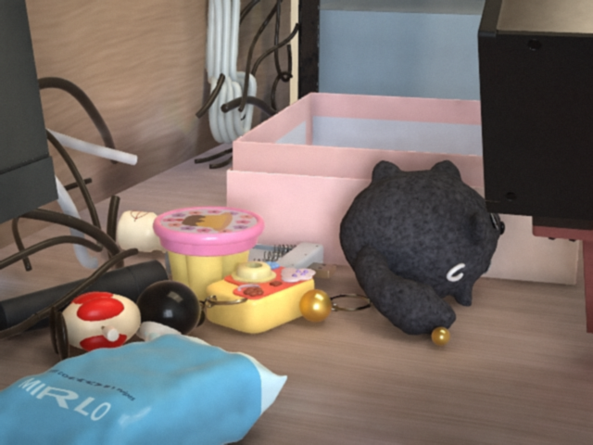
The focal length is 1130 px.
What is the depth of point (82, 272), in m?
0.623
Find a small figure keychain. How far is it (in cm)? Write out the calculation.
Position in the image: (163, 300)
Endpoints: (49, 331), (216, 297)
Apparent size = sqrt((216 - 49)^2 + (331 - 297)^2) = 170 px
True size ≈ 8.0 cm
Depth = focal length * true size / apparent size = 1130 * 8.0 / 170 = 53.2 cm
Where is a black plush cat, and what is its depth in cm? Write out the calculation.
Position in the image: (412, 265)
Endpoints: (353, 201), (478, 278)
Apparent size = sqrt((478 - 353)^2 + (278 - 201)^2) = 147 px
True size ≈ 7.5 cm
Depth = focal length * true size / apparent size = 1130 * 7.5 / 147 = 57.7 cm
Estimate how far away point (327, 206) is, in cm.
63.2
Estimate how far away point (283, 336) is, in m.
0.531
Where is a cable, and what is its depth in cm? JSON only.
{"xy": [89, 282], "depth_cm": 53.9}
